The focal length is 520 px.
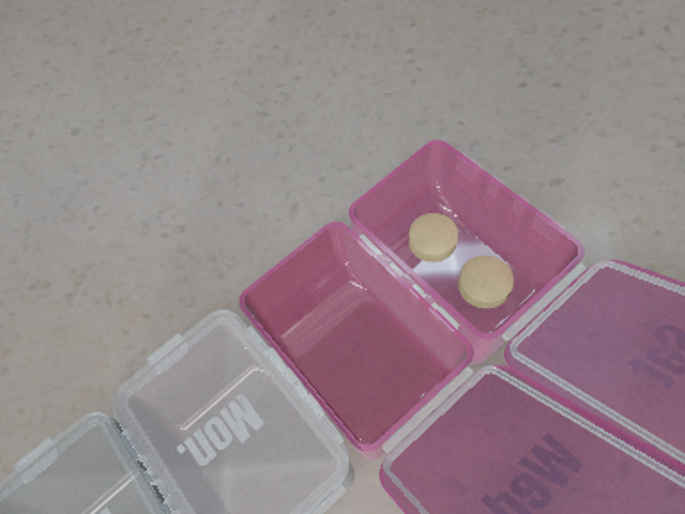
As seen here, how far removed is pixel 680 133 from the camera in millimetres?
134

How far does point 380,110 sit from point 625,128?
6.2 cm

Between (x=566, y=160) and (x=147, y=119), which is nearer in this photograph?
(x=566, y=160)

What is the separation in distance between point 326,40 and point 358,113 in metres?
0.03

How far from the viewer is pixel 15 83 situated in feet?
0.56

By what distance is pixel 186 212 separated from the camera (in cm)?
13.9

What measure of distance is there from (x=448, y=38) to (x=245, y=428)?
125 mm

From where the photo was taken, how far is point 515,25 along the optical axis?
156 mm

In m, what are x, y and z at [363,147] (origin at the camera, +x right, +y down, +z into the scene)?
(0.006, -0.029, 0.142)

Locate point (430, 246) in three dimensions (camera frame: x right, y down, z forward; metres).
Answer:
(0.019, -0.002, 0.117)

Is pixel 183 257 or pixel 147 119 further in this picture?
pixel 147 119

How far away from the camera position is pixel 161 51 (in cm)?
16.8

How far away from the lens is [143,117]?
15.6 cm

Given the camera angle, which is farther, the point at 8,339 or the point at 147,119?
the point at 147,119

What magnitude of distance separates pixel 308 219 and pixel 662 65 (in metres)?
0.10

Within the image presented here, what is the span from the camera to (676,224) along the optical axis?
124mm

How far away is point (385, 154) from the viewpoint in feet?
0.46

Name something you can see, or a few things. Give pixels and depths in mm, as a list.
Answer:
- cream pill [487, 274]: 112 mm
